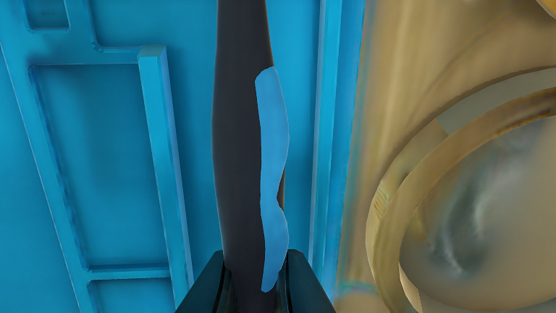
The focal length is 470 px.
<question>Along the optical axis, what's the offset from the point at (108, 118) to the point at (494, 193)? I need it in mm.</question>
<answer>22 mm</answer>
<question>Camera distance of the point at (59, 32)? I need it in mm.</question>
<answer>114 mm</answer>
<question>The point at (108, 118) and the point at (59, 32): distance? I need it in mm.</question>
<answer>26 mm</answer>
